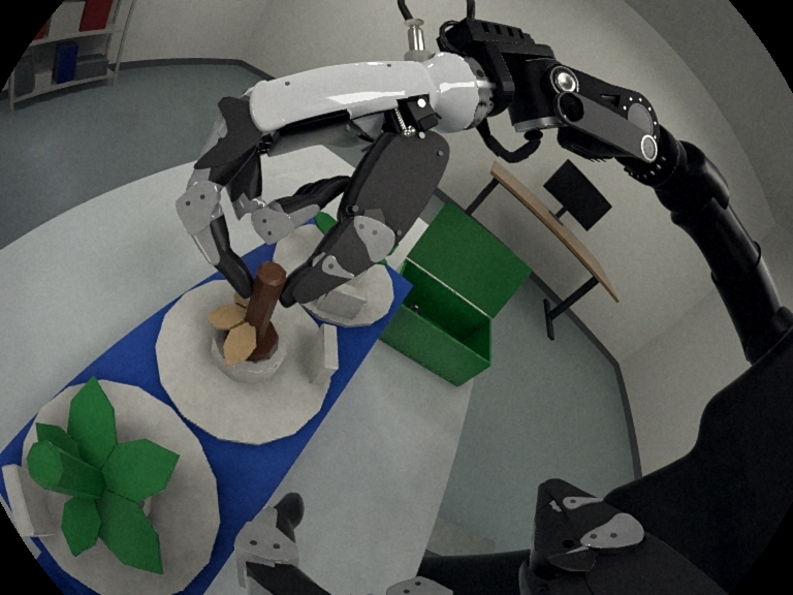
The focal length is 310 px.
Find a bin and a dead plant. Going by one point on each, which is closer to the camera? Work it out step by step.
Bin: pixel (484, 260), depth ≈ 42.8 cm
Dead plant: pixel (255, 322), depth ≈ 12.8 cm
Depths: 12.8 < 42.8
Closer: dead plant
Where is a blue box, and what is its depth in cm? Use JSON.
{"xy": [250, 475], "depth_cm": 12.0}
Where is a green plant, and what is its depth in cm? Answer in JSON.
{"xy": [94, 460], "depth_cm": 6.1}
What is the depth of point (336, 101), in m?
0.103
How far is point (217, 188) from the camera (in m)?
0.096
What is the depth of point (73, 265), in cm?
20.4
